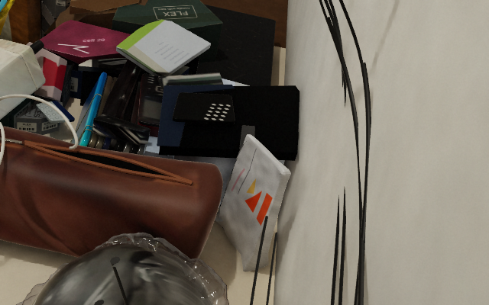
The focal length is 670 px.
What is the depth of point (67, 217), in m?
0.745
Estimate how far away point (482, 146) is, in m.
0.310
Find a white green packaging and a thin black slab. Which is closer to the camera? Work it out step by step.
White green packaging: at (168, 52), depth: about 96.8 cm
Thin black slab: at (195, 110), depth: about 87.4 cm
Compare the depths: 87.4 < 96.8
Closer to the camera: thin black slab
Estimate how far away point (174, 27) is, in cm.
98.5
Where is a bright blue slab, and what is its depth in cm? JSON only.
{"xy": [92, 101], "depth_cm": 93.3}
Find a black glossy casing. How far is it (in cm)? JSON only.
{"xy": [132, 133], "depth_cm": 85.3}
